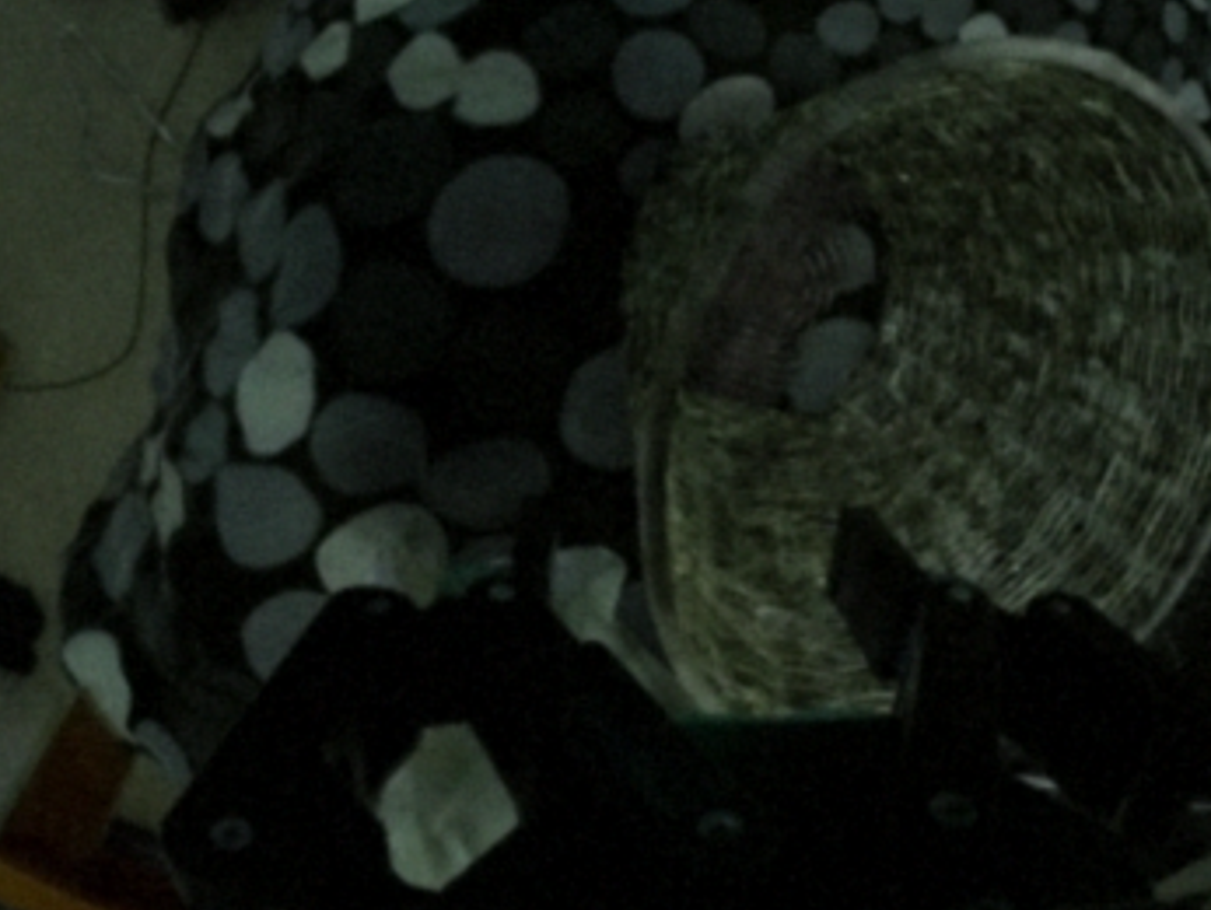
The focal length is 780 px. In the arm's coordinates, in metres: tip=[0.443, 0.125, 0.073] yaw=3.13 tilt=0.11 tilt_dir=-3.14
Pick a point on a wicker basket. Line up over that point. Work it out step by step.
Wicker basket: at (764, 173)
Spot straight below the gripper: (653, 460)
Offset right in the image ≈ 0.022 m
Offset up in the image ≈ 0.077 m
Image right, in the arm's axes = (cos(yaw), sin(yaw)) = (cos(3.13), sin(3.13)) = (-1.000, 0.012)
Image up, in the arm's axes = (-sin(yaw), cos(yaw)) = (-0.012, -1.000)
Move = offset right × image right + offset up × image up = 0.022 × (-1.000, 0.012) + 0.077 × (-0.012, -1.000) = (-0.023, -0.077) m
Goal = tip + move = (0.443, 0.125) + (-0.023, -0.077) = (0.420, 0.048) m
Distance to move = √((-0.023)² + (-0.077)²) = 0.080 m
Lined up before moving (within 0.02 m)? 0.080 ≥ 0.02, so no
